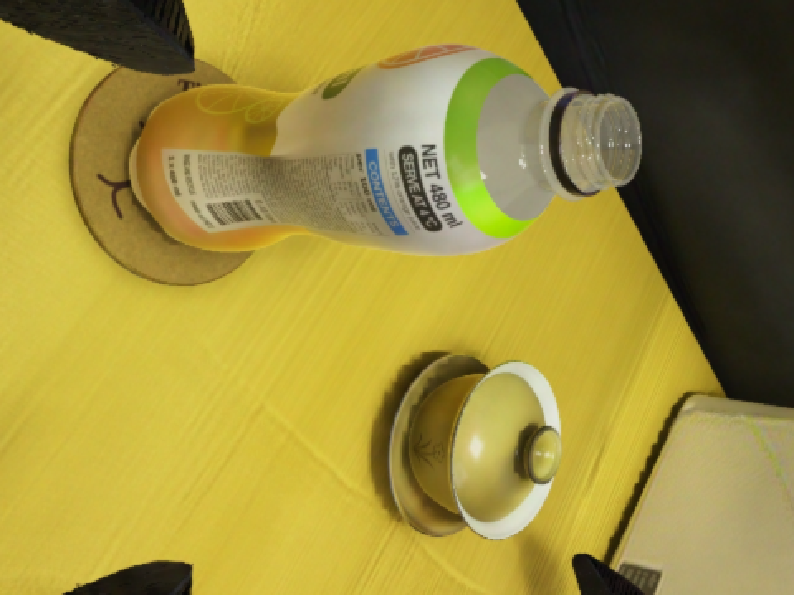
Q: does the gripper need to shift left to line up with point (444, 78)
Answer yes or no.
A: no
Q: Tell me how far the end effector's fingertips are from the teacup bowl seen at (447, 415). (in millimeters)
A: Distance is 272 millimeters.
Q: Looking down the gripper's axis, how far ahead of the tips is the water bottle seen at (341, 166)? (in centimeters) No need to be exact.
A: 9 centimeters more.
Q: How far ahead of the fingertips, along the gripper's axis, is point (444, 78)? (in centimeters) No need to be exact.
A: Looks like 8 centimeters.
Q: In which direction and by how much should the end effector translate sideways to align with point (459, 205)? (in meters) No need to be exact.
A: 0.04 meters to the right, more or less.
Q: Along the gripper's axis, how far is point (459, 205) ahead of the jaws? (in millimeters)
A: Looks like 79 millimeters.
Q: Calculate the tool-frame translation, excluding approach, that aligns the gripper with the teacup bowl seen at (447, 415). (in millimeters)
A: Shift 12 millimeters to the left and 54 millimeters down.
